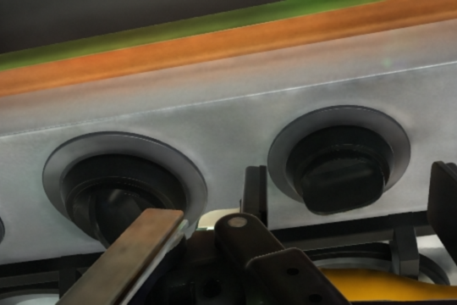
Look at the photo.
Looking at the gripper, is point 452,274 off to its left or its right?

Right, judging by the image.

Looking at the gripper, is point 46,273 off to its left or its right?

Left, judging by the image.

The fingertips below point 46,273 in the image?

No.

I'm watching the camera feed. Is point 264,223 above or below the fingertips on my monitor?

In the image, point 264,223 is below the fingertips.

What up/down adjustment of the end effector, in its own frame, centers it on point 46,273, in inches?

Move the gripper 2.1 inches down.

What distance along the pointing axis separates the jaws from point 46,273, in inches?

Still 1.1 inches.

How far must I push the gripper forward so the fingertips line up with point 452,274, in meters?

Point 452,274: 0.041 meters.

